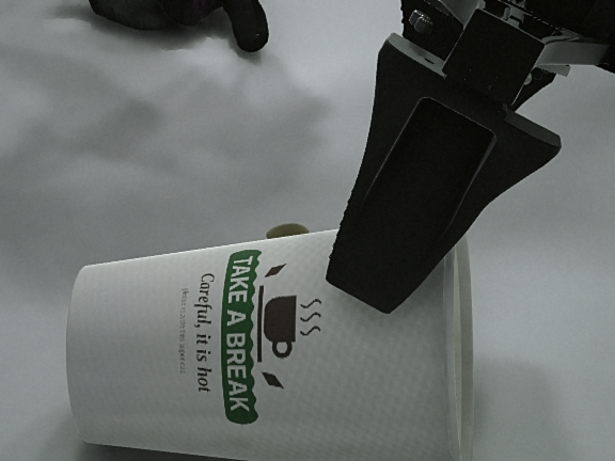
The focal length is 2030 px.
What's the camera depth reading for point (x=407, y=307), in centimetres? Leave out the unit. Answer: 57.9
What's the camera depth reading for point (x=325, y=348), in centimetres? Leave out the unit. Answer: 58.4
What's the camera depth reading for point (x=293, y=159), in centimetres? Leave out the unit. Answer: 78.3
What's the camera depth reading for point (x=121, y=25), in centimetres? Leave out the unit. Answer: 86.7
